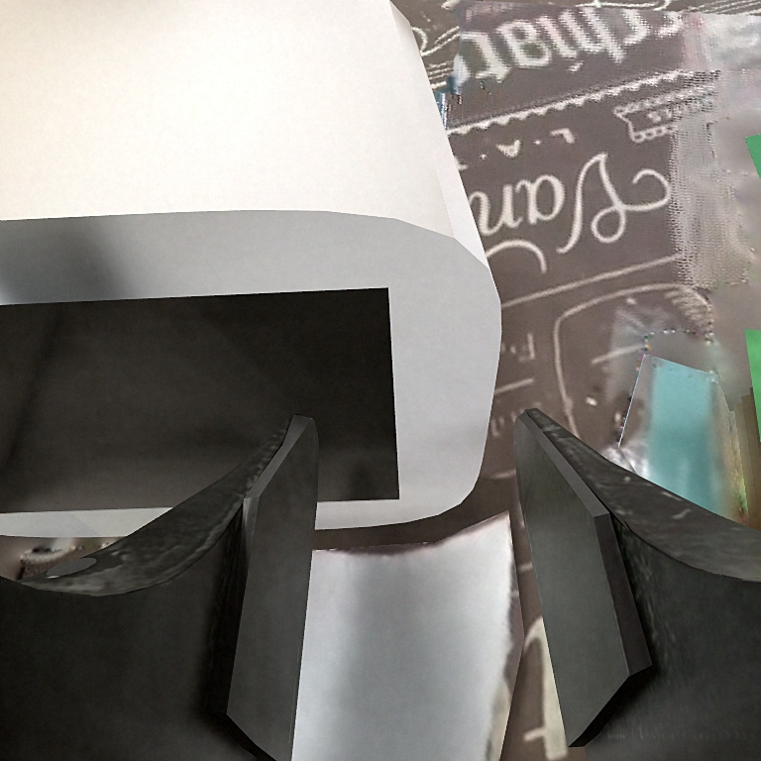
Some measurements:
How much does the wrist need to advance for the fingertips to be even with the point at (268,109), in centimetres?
2.2cm
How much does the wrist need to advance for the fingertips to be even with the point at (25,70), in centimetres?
4.2cm
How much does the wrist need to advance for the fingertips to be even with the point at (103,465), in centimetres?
0.9cm
